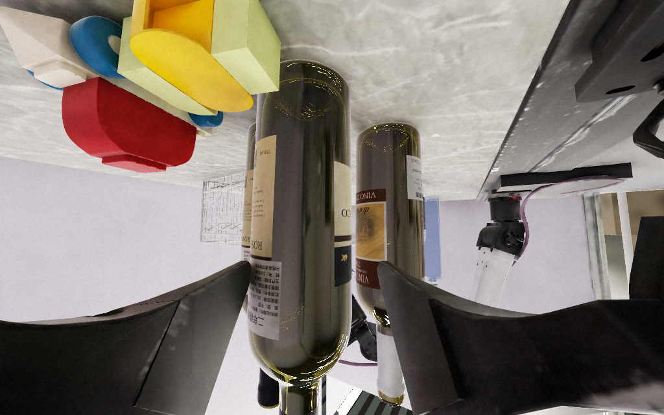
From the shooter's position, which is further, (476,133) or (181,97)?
(476,133)

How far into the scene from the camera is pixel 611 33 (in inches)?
4.44

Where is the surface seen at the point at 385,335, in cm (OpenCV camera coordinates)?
(5.6, 13.4, 22.4)

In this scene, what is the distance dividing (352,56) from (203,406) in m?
0.205

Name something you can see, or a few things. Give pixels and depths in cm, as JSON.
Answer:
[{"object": "dark wine bottle", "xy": [313, 149], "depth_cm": 13.5}, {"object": "lime toy brick", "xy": [241, 29], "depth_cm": 9.9}, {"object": "red toy", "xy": [144, 144], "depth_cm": 14.5}, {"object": "wire wine rack", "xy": [201, 238], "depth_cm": 50.6}]

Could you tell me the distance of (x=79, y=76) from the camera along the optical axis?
0.383ft

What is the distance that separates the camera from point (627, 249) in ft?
3.568

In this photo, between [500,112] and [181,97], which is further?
[500,112]

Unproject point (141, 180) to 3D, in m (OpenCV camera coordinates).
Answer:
(-0.464, -0.066, 0.523)

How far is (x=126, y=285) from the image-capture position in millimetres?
498

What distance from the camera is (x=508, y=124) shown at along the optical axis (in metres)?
0.232

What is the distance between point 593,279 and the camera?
62.8 cm

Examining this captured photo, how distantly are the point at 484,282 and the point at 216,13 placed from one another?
65.4cm

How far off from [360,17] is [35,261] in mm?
651

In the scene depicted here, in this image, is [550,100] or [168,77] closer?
[168,77]

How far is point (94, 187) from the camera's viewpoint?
45.4 cm

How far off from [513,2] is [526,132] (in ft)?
0.632

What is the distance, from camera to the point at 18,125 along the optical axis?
247mm
